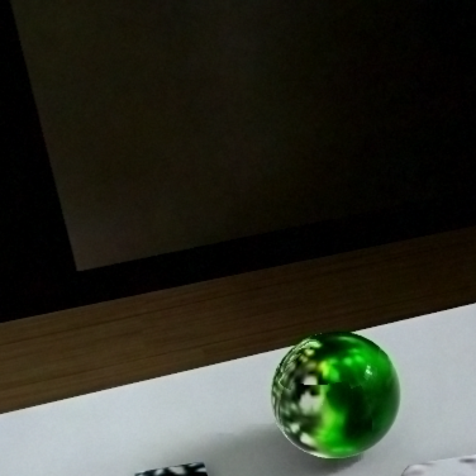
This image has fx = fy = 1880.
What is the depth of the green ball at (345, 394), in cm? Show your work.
True size ≈ 6.4 cm
Opposite edges: (270, 394), (401, 394)
Apparent size = 401 - 270 = 131 px
Depth = focal length × true size / apparent size = 1880 × 6.4 / 131 = 91.8 cm
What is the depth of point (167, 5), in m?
2.545
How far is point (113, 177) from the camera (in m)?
2.661
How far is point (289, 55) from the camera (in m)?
2.583
